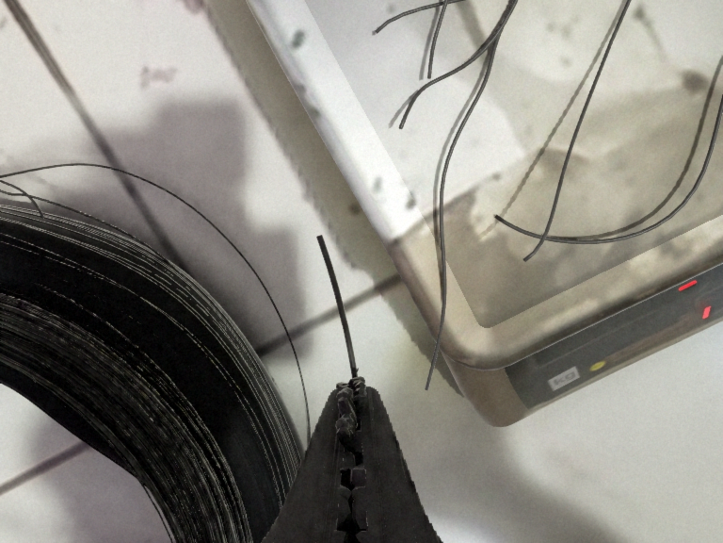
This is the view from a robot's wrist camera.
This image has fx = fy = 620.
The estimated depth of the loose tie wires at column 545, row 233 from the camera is 16.0 centimetres.
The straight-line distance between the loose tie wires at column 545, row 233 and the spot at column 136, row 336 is 19.3 centimetres.
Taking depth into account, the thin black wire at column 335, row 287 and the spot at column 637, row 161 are 11.7 centimetres apart.
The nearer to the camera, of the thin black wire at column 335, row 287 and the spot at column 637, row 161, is the thin black wire at column 335, row 287.
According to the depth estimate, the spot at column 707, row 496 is 35.6 centimetres from the camera.
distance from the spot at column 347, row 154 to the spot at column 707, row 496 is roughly 31.1 centimetres
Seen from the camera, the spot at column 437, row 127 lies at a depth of 18.1 centimetres.
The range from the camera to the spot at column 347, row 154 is 18.2 centimetres.
